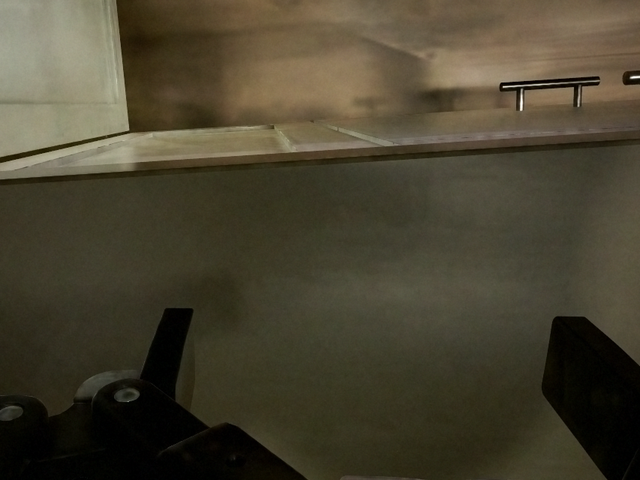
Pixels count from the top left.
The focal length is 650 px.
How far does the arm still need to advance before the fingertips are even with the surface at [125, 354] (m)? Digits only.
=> 0.063
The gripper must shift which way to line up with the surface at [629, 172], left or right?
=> right
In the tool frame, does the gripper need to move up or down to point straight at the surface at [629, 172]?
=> up
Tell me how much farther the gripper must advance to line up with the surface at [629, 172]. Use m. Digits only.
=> 0.073
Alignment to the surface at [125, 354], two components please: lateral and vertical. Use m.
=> left by 0.077, then down by 0.046
